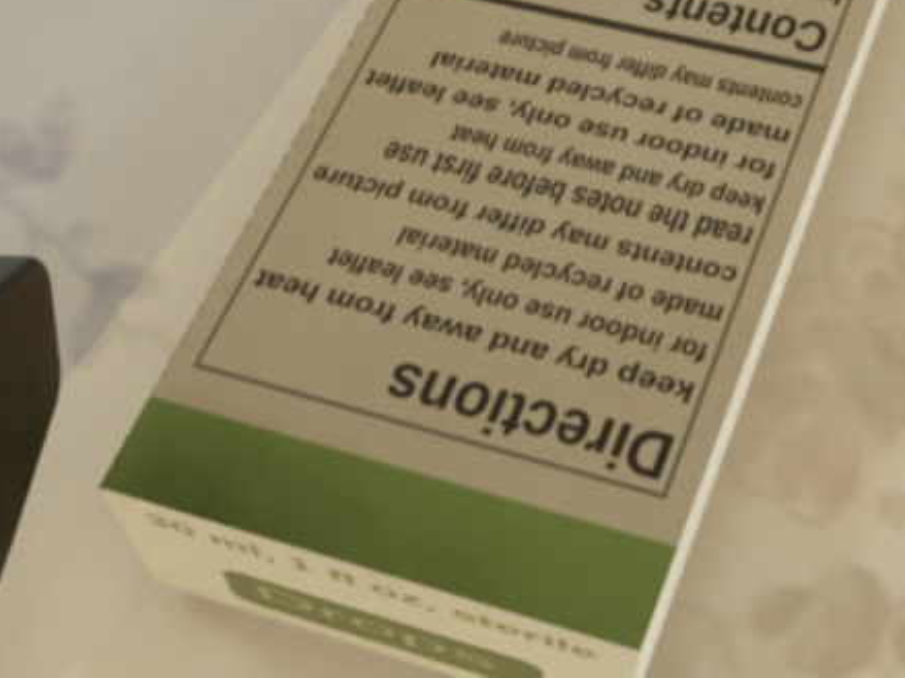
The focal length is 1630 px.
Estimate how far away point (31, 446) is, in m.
0.106
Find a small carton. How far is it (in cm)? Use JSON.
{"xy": [572, 102], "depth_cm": 14.6}
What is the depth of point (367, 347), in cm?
13.4
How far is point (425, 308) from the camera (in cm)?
13.6
